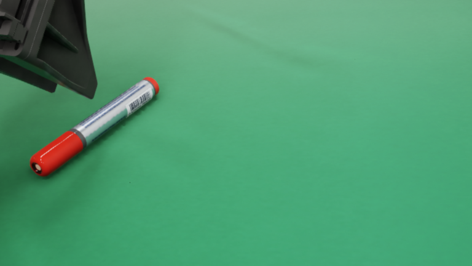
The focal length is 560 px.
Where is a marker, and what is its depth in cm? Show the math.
Pixel: (114, 116)
Opposite edges: (109, 102), (122, 120)
Span in pixels = √((122 − 109)² + (120 − 102)²) = 22 px
Physical span ≈ 1.7 cm
Distance = focal length × physical span / span in pixels = 560 × 1.7 / 22 = 43.3 cm
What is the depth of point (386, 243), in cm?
28.1
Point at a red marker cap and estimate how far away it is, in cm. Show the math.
Pixel: (67, 140)
Opposite edges: (33, 170), (79, 137)
Span in pixels = √((79 − 33)² + (170 − 137)²) = 57 px
Physical span ≈ 3.8 cm
Distance = focal length × physical span / span in pixels = 560 × 3.8 / 57 = 37.3 cm
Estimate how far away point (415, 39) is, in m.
0.501
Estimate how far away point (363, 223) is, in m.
0.297
